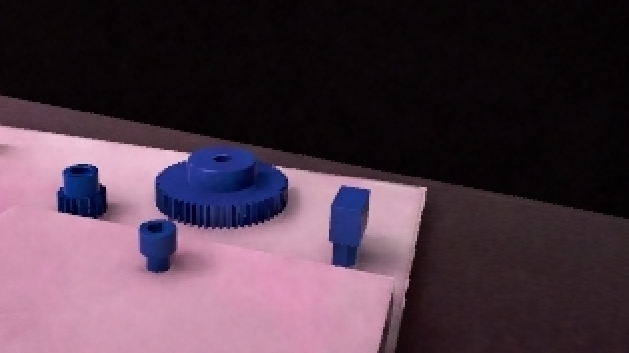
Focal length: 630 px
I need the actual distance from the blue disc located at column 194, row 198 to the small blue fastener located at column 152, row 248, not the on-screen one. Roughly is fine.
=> 0.07 meters
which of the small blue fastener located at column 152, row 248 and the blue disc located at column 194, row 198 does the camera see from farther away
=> the blue disc
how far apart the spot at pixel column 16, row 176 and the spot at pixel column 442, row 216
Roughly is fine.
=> 0.21 meters
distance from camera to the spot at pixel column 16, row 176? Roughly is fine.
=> 0.30 meters
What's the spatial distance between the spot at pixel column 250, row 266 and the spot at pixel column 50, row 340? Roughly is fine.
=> 0.07 meters
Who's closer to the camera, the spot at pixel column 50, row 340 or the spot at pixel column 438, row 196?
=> the spot at pixel column 50, row 340
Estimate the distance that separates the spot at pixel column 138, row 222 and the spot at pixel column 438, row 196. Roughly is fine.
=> 0.15 meters
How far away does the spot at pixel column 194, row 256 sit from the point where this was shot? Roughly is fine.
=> 0.22 meters
